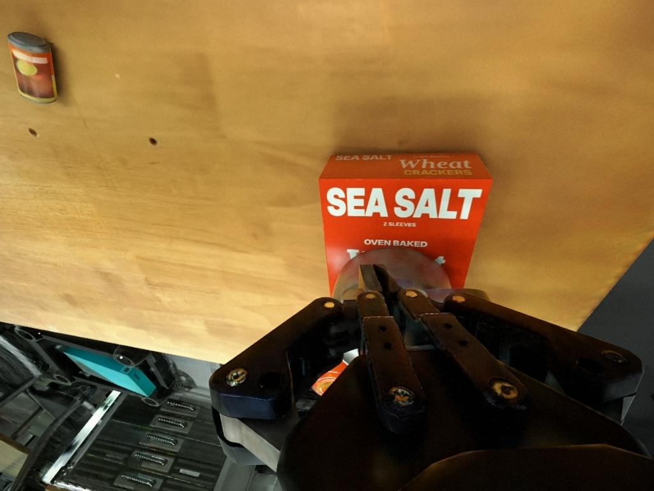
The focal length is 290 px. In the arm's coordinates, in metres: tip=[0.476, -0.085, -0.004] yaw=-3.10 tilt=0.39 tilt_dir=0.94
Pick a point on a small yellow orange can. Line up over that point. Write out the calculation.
Small yellow orange can: pixel (38, 87)
Going straight down, the gripper lands at: (378, 203)
Offset right in the image ≈ -0.336 m
Offset up in the image ≈ 0.074 m
Image right, in the arm's axes = (cos(yaw), sin(yaw)) = (cos(-3.10), sin(-3.10)) = (-0.999, -0.042)
Image up, in the arm's axes = (-sin(yaw), cos(yaw)) = (0.042, -0.999)
Move = offset right × image right + offset up × image up = -0.336 × (-0.999, -0.042) + 0.074 × (0.042, -0.999) = (0.339, -0.060) m
New position = tip + move = (0.476, -0.085) + (0.339, -0.060) = (0.815, -0.145) m
Length of the move = √(0.339² + (-0.060)²) = 0.344 m
Already lined up (within 0.02 m)? 0.344 ≥ 0.02, so no
